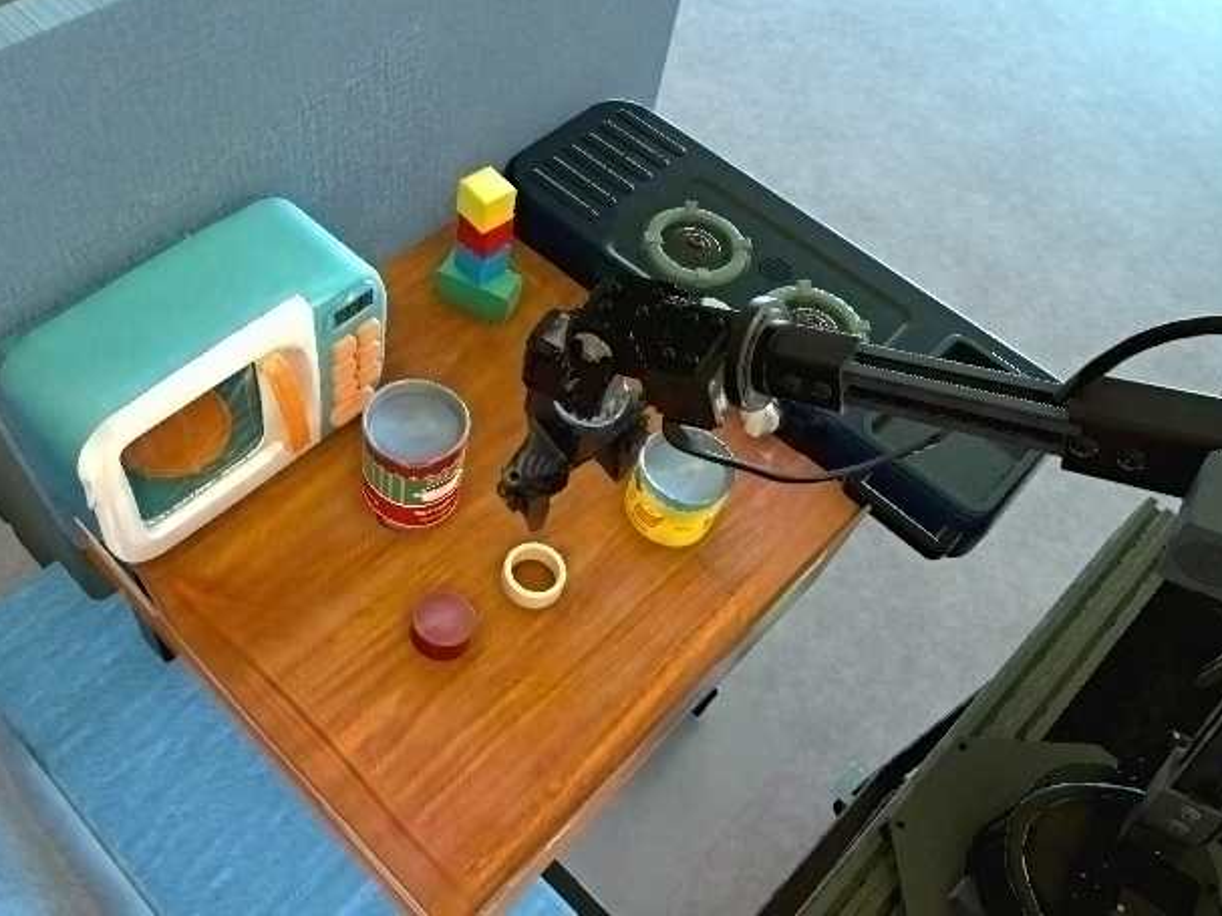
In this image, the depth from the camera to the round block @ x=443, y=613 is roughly 692 millimeters.
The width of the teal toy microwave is 238 millimeters.
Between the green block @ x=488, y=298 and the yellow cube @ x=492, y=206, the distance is 91 millimeters.
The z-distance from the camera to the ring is 706 millimeters.
